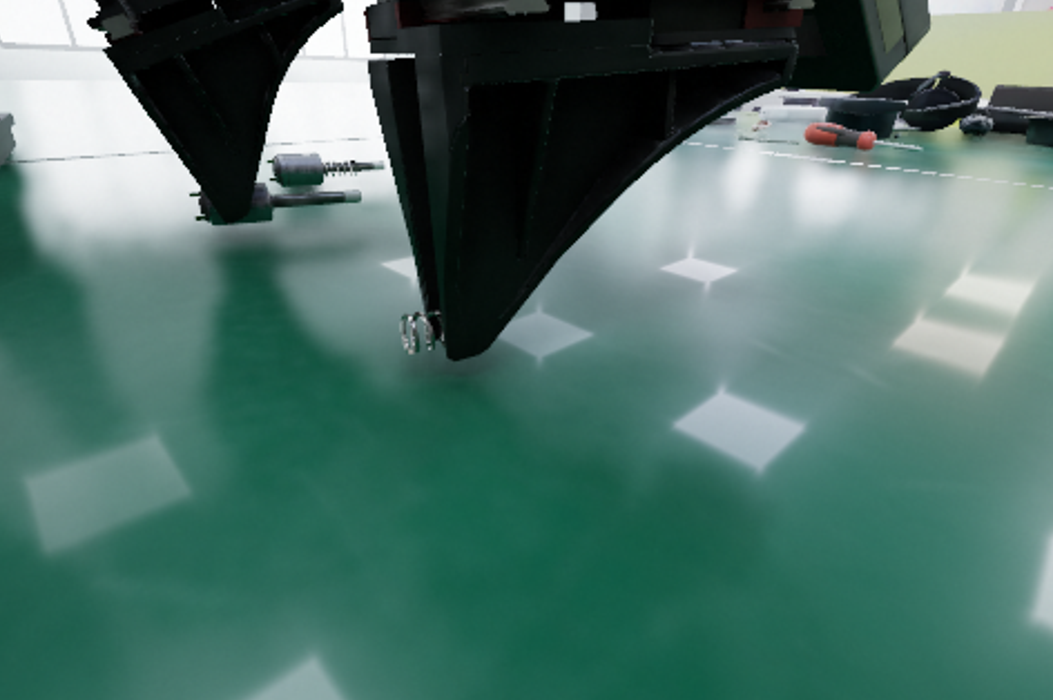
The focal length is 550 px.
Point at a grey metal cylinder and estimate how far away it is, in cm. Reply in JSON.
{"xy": [311, 175], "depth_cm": 41.1}
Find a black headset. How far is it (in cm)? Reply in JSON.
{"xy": [868, 110], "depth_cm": 82.7}
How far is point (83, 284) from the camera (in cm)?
22.8
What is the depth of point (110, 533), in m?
0.109
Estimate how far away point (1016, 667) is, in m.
0.090
